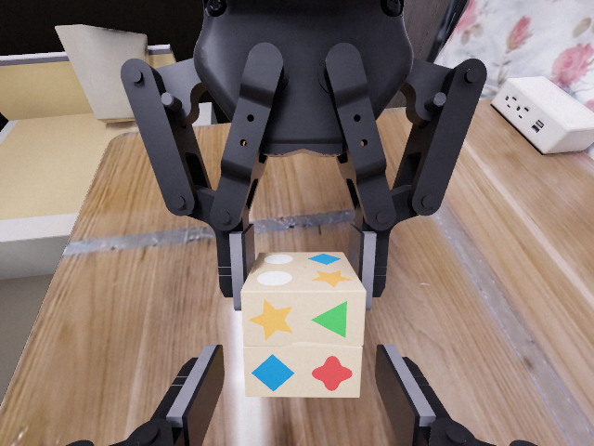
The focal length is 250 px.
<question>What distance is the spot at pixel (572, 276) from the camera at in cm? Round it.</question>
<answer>27 cm</answer>
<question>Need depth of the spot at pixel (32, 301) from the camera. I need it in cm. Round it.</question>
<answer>112 cm</answer>
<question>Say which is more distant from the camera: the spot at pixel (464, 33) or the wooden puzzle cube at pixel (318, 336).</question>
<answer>the spot at pixel (464, 33)</answer>
